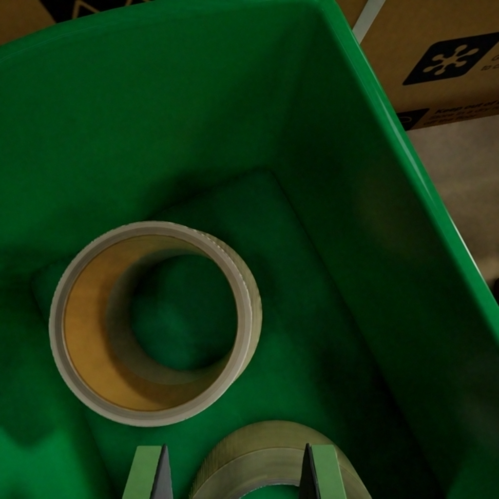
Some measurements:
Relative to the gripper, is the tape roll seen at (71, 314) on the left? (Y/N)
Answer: Y.
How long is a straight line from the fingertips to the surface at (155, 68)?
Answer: Roughly 152 mm.
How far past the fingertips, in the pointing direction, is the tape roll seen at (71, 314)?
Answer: Roughly 63 mm.
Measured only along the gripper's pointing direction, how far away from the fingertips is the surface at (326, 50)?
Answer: Roughly 76 mm.
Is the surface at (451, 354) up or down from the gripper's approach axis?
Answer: Up.
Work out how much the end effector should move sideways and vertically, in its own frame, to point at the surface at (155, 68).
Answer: Left 34 mm and up 120 mm.
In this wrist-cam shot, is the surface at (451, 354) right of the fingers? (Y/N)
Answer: Y.
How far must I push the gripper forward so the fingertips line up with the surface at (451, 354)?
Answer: Roughly 42 mm.
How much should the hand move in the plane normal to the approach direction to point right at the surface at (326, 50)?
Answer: Right 33 mm and up 125 mm.
